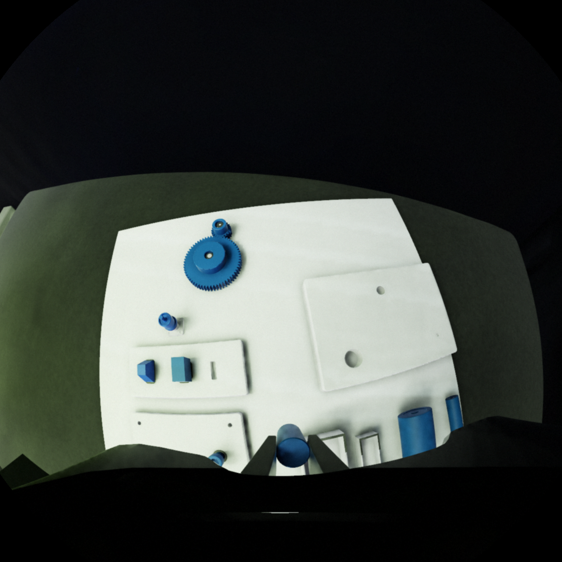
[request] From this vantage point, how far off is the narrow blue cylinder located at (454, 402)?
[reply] Approx. 7 in.
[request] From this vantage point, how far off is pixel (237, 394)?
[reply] Approx. 7 in.
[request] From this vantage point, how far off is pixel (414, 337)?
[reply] Approx. 8 in.
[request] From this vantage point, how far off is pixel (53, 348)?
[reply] Approx. 8 in.
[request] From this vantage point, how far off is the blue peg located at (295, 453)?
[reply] Approx. 4 in.
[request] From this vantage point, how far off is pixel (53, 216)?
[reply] Approx. 12 in.
